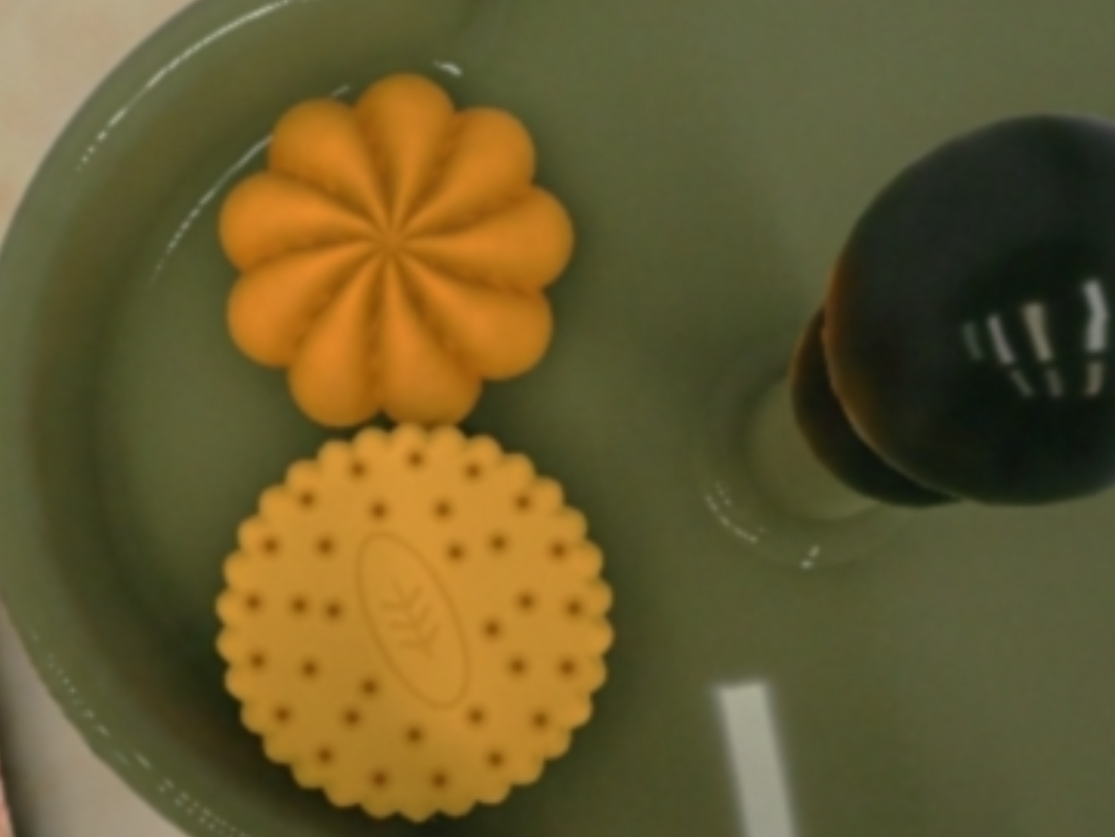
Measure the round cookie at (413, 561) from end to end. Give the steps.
Actual size ≈ 4.6 cm
Edges: (413, 423), (413, 817)
Size in the image = 817 - 423 = 394 px
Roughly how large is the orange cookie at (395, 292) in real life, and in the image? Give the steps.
Actual size ≈ 4.3 cm
Edges: (395, 74), (395, 420)
Size in the image = 420 - 74 = 346 px
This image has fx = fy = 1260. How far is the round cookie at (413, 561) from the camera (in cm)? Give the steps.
Depth = focal length × actual size / size in the image = 1260 × 4.6 / 394 = 14.7 cm
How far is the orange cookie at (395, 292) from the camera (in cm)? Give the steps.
Depth = focal length × actual size / size in the image = 1260 × 4.3 / 346 = 15.7 cm
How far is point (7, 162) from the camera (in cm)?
44.8
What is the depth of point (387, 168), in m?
0.155
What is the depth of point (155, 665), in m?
0.156
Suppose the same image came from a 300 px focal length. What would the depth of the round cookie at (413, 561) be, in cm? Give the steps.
Depth = focal length × actual size / size in the image = 300 × 4.6 / 394 = 3.5 cm
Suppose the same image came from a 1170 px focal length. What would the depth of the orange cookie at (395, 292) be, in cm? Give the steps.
Depth = focal length × actual size / size in the image = 1170 × 4.3 / 346 = 14.5 cm
